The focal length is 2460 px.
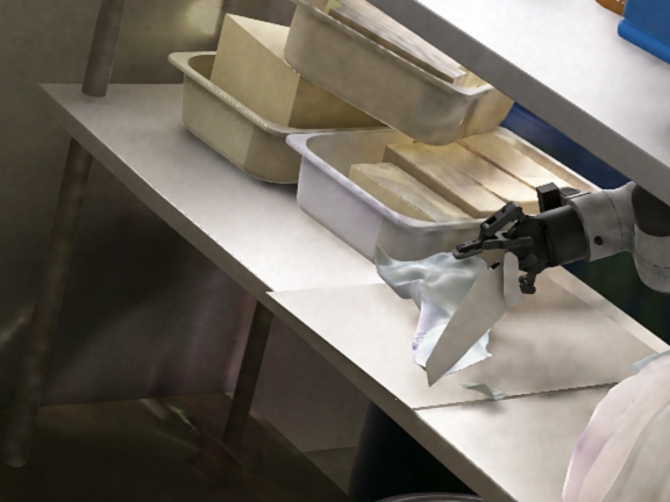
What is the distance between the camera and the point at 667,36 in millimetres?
3008

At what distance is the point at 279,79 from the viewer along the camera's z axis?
3592 millimetres

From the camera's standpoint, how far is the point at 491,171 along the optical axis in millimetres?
3562

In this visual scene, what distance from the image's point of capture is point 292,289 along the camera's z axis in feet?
10.737

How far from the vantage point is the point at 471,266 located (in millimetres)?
3273

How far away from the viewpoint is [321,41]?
3513mm

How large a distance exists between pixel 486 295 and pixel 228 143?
70.2cm

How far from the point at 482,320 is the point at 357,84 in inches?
22.91

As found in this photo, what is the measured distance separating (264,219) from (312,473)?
0.873m

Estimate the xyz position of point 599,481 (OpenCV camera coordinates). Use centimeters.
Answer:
(29.8, 26.0, 277.5)

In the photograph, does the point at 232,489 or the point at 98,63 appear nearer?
the point at 98,63

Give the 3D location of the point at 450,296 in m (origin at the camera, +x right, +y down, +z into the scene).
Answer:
(0.150, 0.060, 3.198)

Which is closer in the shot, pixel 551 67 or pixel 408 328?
pixel 551 67

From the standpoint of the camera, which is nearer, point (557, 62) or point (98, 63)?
point (557, 62)

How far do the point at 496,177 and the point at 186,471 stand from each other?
0.899 metres

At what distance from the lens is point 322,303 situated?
324.3cm

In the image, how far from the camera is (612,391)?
2812mm
